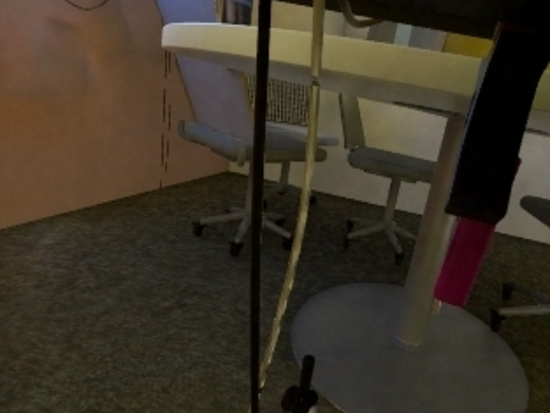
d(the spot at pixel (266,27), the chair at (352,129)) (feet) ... 5.8
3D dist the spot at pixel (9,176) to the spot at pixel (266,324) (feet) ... 3.5
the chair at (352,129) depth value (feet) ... 5.9
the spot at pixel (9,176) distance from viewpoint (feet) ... 5.1
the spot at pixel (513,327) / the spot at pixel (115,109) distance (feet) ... 6.3
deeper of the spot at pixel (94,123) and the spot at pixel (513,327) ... spot at pixel (94,123)
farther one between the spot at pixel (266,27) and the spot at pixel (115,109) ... spot at pixel (115,109)
